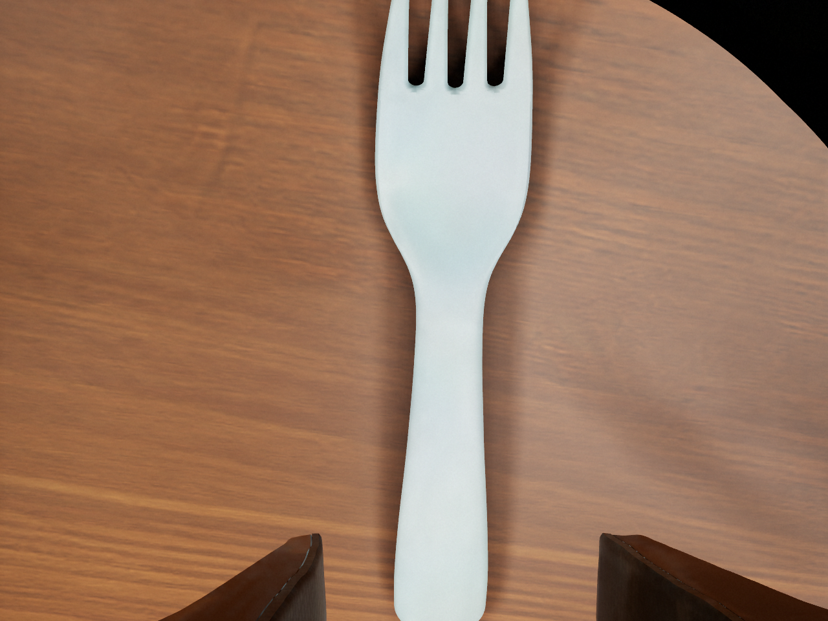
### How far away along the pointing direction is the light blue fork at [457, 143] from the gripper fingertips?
46 millimeters

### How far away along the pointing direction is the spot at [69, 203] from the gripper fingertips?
53 millimeters

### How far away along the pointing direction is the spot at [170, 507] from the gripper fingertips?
75 millimeters

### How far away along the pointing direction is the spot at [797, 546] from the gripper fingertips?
80 millimeters

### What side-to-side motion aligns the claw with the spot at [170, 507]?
Left 62 millimeters

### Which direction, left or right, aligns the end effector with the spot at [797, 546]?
Right

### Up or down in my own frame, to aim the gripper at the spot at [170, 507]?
Down

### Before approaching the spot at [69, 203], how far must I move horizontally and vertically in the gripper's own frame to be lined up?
Left 67 millimeters, up 39 millimeters

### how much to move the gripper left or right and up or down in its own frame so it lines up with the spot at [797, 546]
Right 83 millimeters, down 46 millimeters

